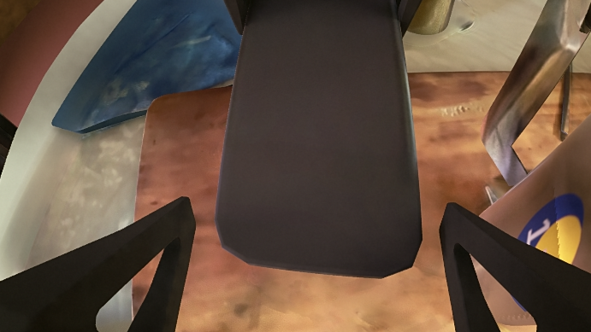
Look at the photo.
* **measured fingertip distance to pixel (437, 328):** 154 mm
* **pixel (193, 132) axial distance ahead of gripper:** 148 mm
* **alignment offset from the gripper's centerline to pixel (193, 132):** Left 105 mm, then down 46 mm
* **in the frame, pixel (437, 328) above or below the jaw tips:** Below
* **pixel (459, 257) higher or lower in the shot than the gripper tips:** Lower
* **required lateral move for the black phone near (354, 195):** Right
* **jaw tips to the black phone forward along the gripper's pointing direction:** 8 mm
